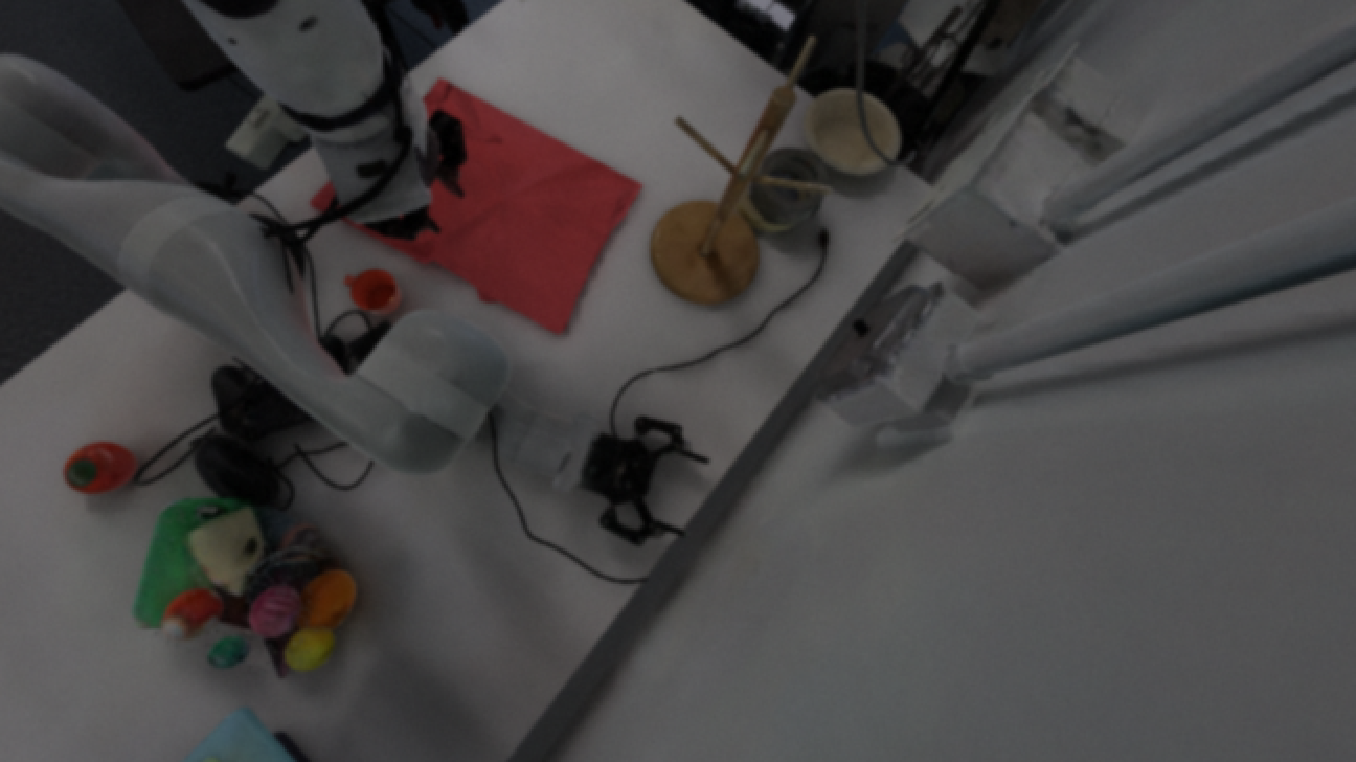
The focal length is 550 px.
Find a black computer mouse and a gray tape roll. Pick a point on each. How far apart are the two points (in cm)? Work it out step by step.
Black computer mouse: pixel (256, 482), depth ≈ 64.2 cm
Gray tape roll: pixel (771, 208), depth ≈ 79.1 cm
Difference across the image ≈ 73.4 cm
Depth difference = 79.1 - 64.2 = 14.9 cm
Distance = sqrt(difference across the image^2 + depth difference^2) = sqrt(73.4^2 + 14.9^2) = 74.9 cm
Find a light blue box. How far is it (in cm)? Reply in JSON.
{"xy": [237, 740], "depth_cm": 51.5}
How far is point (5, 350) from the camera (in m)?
1.367
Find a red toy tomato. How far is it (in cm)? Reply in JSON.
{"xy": [97, 472], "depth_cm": 62.1}
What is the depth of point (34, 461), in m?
0.657
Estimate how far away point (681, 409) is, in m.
0.751
